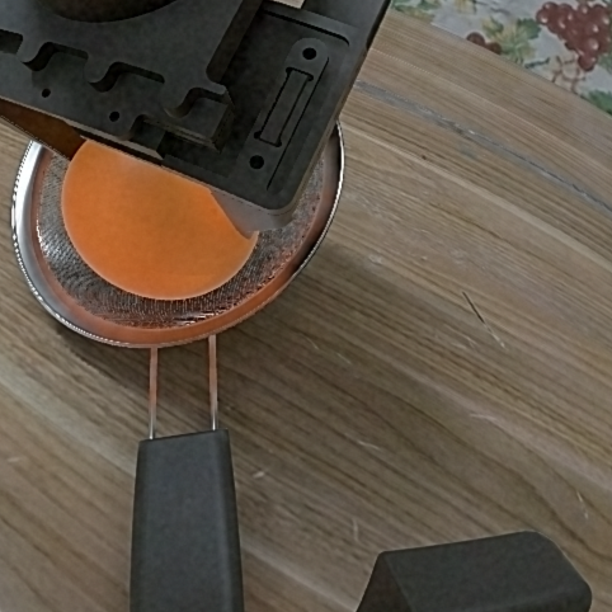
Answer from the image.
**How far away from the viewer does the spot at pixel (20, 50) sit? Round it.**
Approx. 11 centimeters

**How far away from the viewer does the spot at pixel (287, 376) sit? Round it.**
Approx. 23 centimeters

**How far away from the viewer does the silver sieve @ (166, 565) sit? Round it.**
Approx. 14 centimeters

